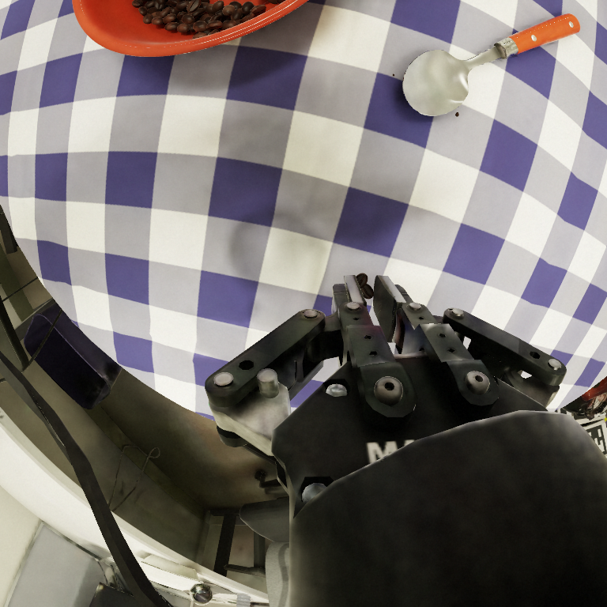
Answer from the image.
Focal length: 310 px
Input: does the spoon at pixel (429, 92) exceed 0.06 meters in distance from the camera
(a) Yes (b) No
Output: a
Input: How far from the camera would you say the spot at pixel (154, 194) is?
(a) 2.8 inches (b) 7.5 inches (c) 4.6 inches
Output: b
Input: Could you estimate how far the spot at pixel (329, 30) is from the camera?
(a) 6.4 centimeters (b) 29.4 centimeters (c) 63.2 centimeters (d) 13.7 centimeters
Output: d
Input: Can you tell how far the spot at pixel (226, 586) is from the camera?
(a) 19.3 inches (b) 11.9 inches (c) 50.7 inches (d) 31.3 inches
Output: d
